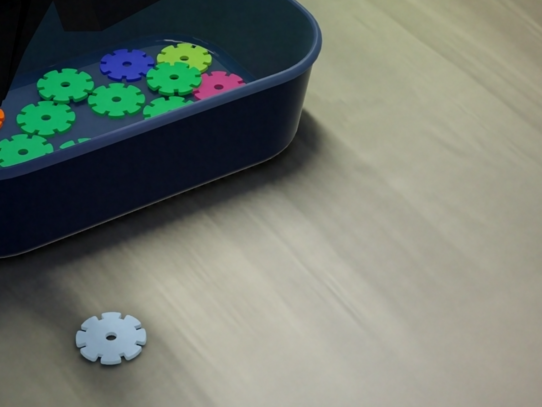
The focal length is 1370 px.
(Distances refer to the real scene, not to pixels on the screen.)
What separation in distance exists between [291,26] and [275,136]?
2.72 inches

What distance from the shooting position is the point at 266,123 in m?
0.728

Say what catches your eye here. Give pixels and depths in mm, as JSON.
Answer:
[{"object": "blue block", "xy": [135, 59], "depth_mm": 826}, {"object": "green notched disc", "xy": [159, 76], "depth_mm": 808}, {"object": "green block", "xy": [43, 127], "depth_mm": 770}, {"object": "pale notched disc", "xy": [98, 341], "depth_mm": 644}]

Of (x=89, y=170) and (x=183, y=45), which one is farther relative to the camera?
(x=183, y=45)

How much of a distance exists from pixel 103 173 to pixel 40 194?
34 millimetres

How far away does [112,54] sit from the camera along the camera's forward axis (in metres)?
0.833

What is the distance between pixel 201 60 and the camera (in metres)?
0.827

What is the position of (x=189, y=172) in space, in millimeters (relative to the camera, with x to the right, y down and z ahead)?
(-43, -16, 719)

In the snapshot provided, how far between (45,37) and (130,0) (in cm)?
28.4

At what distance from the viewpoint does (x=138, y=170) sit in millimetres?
693

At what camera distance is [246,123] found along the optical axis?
0.718m

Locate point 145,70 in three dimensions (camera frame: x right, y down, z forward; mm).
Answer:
(-75, -80, 818)

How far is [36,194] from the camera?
2.167 feet

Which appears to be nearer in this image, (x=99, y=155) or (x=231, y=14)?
(x=99, y=155)

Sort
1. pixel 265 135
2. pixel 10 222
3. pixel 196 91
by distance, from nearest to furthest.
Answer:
pixel 10 222 < pixel 265 135 < pixel 196 91

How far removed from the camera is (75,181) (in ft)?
2.199

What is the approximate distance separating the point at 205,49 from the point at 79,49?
7.6 centimetres

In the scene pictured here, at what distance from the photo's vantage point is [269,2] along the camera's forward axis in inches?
30.76
